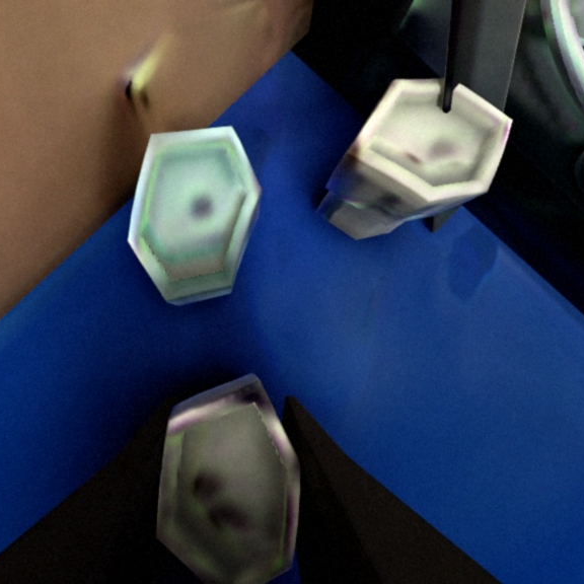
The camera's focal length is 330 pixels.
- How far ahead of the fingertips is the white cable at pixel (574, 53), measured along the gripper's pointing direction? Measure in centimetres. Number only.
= 9.3
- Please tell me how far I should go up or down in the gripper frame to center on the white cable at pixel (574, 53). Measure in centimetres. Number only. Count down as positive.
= -11.1
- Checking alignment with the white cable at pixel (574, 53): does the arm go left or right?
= right
